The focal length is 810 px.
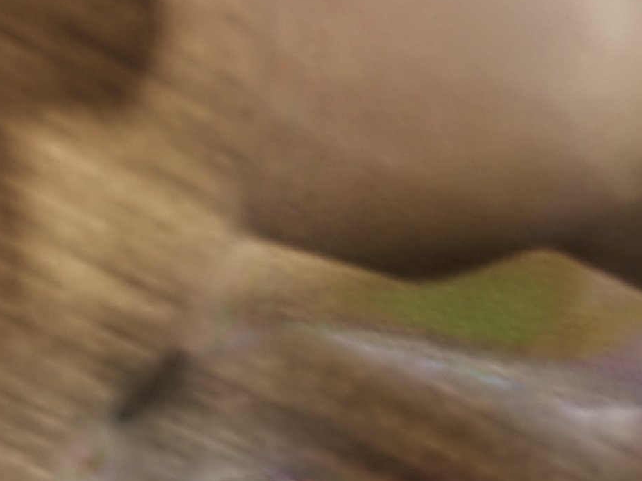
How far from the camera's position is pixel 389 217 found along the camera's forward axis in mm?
119

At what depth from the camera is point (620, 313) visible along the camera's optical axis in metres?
0.124

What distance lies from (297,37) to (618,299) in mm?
62

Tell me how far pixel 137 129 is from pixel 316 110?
0.025 m

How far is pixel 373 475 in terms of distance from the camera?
0.448ft

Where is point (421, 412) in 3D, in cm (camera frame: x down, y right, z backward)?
(2.8, 1.6, -13.2)

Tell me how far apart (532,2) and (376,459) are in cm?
7.6

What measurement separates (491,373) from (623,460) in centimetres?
2.9

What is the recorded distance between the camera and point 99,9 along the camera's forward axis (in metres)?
0.110

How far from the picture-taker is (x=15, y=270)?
12.4cm

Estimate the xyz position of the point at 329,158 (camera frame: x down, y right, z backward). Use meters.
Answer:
(-0.012, 0.001, -0.116)

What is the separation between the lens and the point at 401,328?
0.414 feet

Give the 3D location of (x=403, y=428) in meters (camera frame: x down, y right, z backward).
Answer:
(0.031, 0.014, -0.133)

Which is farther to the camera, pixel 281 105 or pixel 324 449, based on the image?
pixel 324 449

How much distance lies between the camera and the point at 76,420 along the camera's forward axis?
0.134m

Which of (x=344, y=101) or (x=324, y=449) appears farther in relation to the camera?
(x=324, y=449)

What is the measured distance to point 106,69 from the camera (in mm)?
113

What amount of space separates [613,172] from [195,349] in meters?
0.068

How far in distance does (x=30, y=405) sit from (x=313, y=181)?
0.197ft

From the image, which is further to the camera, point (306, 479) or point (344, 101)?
point (306, 479)

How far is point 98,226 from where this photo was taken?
0.121 metres
